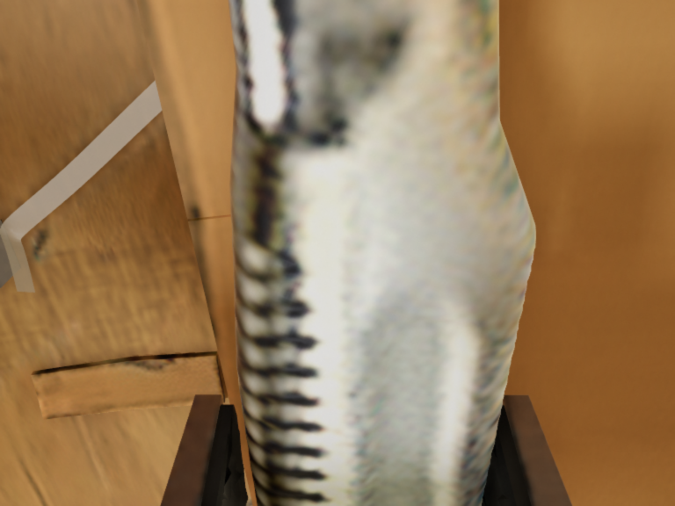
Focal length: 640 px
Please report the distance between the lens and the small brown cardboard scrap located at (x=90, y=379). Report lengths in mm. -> 258 millimeters or so.
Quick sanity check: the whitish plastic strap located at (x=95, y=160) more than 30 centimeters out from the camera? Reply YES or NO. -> NO
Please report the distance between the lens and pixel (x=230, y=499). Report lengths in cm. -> It's roughly 9.3 centimeters from the lens.
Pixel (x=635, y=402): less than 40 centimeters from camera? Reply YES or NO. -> YES
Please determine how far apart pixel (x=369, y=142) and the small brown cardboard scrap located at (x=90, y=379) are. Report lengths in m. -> About 0.228 meters apart.
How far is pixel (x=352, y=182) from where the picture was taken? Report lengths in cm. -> 6.5 centimeters or so.
